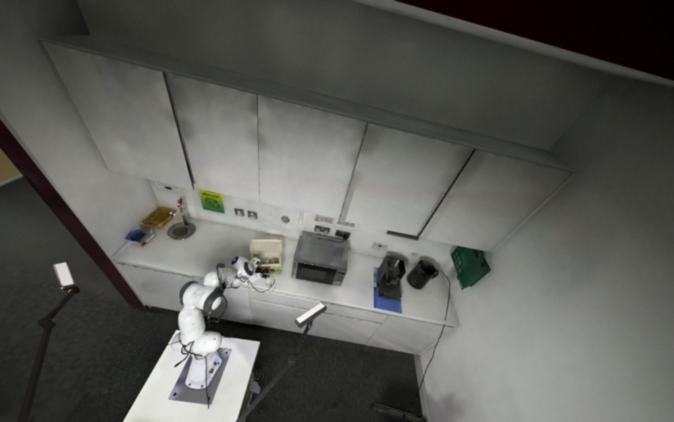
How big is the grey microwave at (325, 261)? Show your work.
Physical span ≈ 43.2 cm
Edge pixels: (294, 256), (346, 265)
Span in pixels = √((346 − 294)² + (265 − 256)²) = 53 px
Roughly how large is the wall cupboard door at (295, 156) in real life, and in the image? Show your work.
Physical span ≈ 58.6 cm
Edge pixels: (258, 147), (352, 171)
Span in pixels = √((352 − 258)² + (171 − 147)²) = 97 px
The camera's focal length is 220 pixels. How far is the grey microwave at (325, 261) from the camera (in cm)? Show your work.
Distance from the camera = focal length × physical span ÷ span in pixels = 220 × 43.2 ÷ 53 = 179.3 cm
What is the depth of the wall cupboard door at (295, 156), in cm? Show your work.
Distance from the camera = focal length × physical span ÷ span in pixels = 220 × 58.6 ÷ 97 = 132.9 cm
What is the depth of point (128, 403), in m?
1.801
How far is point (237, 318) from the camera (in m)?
2.237
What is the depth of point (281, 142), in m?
1.310
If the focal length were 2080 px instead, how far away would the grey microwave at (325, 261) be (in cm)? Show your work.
Distance from the camera = focal length × physical span ÷ span in pixels = 2080 × 43.2 ÷ 53 = 1695.4 cm
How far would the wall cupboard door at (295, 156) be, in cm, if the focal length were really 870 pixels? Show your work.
Distance from the camera = focal length × physical span ÷ span in pixels = 870 × 58.6 ÷ 97 = 525.6 cm
